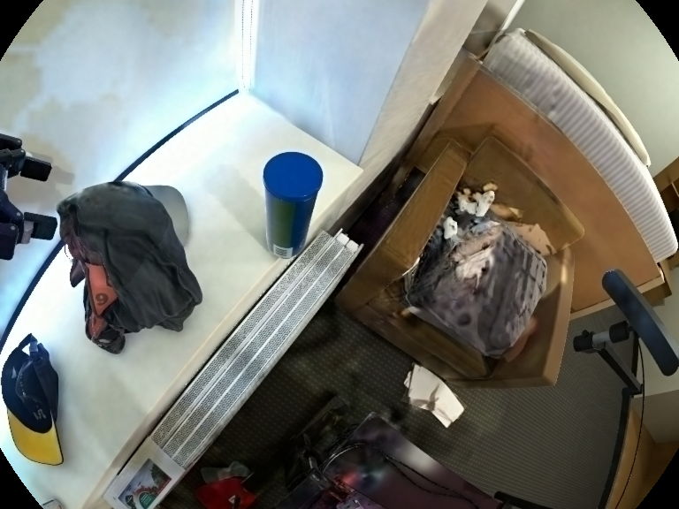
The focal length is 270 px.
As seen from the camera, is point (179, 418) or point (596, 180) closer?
point (179, 418)

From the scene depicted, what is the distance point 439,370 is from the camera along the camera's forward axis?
3.612 feet

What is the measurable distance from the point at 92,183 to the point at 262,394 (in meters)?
1.038

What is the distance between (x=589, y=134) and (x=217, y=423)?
1.513 metres

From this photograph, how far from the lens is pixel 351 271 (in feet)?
4.553

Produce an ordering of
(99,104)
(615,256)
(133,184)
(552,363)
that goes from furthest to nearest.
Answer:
(615,256) → (552,363) → (99,104) → (133,184)

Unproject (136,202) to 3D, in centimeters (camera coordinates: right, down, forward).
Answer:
(-22.2, -5.7, 23.3)

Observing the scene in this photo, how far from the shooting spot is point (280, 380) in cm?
109.8

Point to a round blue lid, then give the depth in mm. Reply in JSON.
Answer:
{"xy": [279, 170], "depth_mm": 328}

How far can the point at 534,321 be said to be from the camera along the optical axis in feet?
2.738

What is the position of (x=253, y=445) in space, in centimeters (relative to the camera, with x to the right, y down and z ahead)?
(-38.3, 85.0, 94.3)

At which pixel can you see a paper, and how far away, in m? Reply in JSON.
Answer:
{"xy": [432, 391], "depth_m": 1.215}

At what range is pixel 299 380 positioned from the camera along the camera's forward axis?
3.663ft

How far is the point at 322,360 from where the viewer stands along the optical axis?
117.5 cm

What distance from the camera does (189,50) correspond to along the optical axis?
0.382 m

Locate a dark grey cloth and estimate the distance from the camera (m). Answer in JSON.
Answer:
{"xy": [93, 223], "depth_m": 0.194}

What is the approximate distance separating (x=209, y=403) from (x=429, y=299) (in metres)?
0.677

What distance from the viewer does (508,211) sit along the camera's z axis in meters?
0.953

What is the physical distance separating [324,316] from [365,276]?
0.499 m

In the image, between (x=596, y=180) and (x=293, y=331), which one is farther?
(x=596, y=180)
